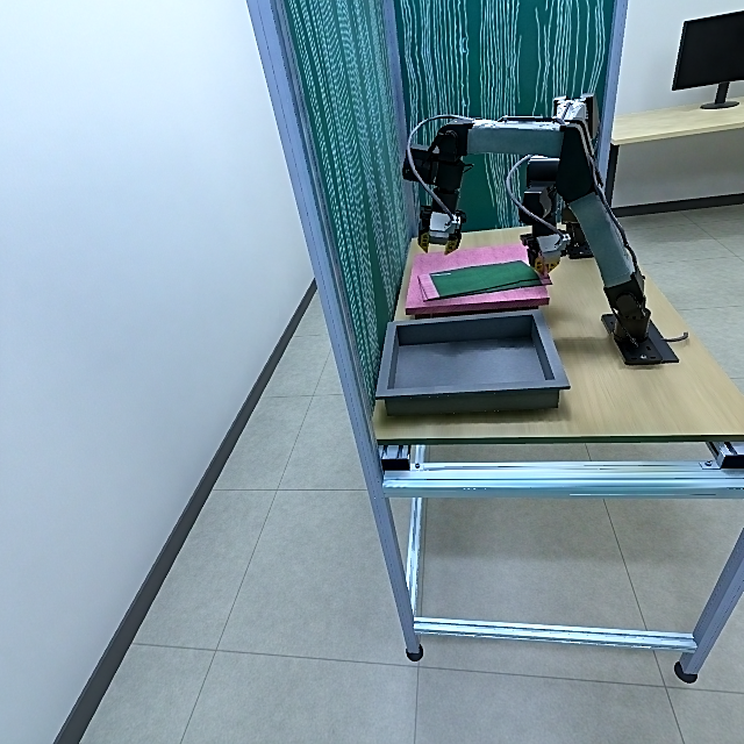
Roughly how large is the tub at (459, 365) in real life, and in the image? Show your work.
Physical size ~ 36.1 cm
Edge pixels: (380, 366), (560, 358)
Size in pixels = sqrt((560 - 380)**2 + (366 - 358)**2) = 180 px
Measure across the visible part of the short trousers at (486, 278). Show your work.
Physical size ~ 32.4 cm
Edge pixels: (419, 287), (547, 270)
Size in pixels = sqrt((547 - 419)**2 + (287 - 270)**2) = 129 px
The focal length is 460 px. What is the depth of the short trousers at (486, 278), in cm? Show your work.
Distance from the camera = focal length * physical size / size in pixels = 460 * 32.4 / 129 = 115.5 cm
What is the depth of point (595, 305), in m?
1.162
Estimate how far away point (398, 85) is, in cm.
150.8
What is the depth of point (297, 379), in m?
2.458
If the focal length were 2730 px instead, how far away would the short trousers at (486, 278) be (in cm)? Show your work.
Distance from the camera = focal length * physical size / size in pixels = 2730 * 32.4 / 129 = 685.7 cm
